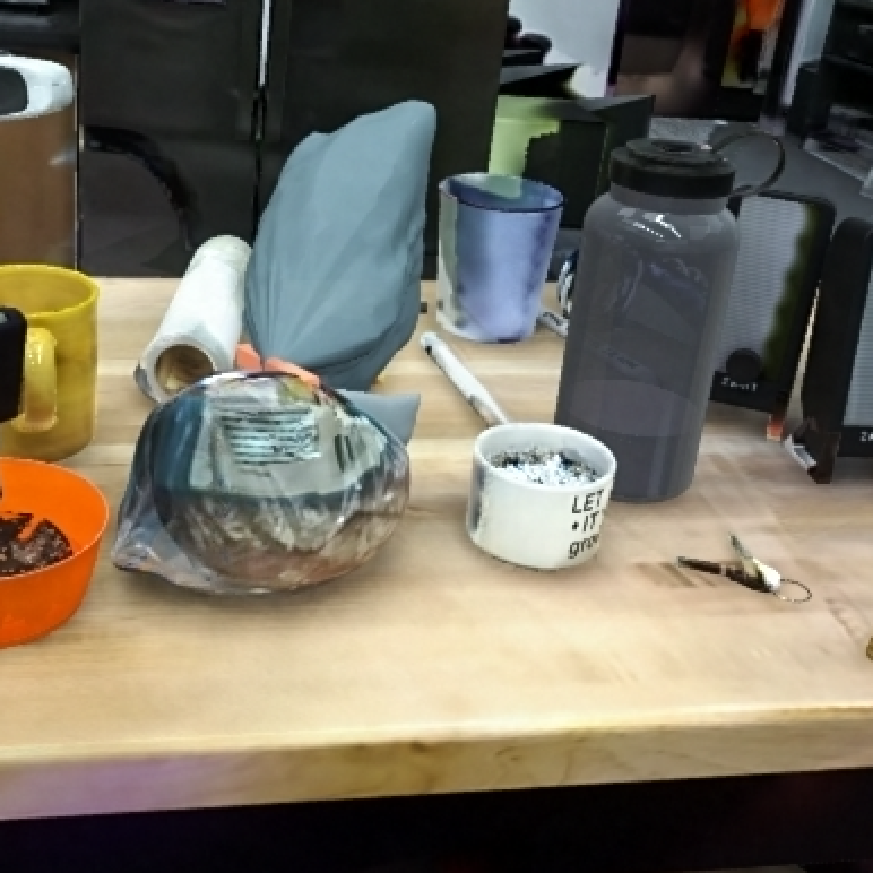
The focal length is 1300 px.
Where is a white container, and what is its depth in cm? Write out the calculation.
Location: (541, 471)
Edges: (470, 489), (607, 503)
Size in the image = sqrt((607 - 470)^2 + (503 - 489)^2) = 138 px
Real size: about 7.6 cm
Distance from the camera = focal length * real size / size in the image = 1300 * 7.6 / 138 = 71.6 cm
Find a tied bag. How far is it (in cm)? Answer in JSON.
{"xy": [297, 476], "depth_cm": 62.4}
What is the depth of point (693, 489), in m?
0.83
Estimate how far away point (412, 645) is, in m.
0.65
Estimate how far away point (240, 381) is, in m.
0.63
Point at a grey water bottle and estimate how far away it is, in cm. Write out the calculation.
Location: (620, 390)
Edges: (621, 502), (666, 197)
Size in the image = sqrt((666 - 621)^2 + (502 - 197)^2) = 308 px
Real size: about 18.7 cm
Distance from the camera = focal length * real size / size in the image = 1300 * 18.7 / 308 = 78.9 cm
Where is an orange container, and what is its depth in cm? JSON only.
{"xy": [66, 491], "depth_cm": 69.2}
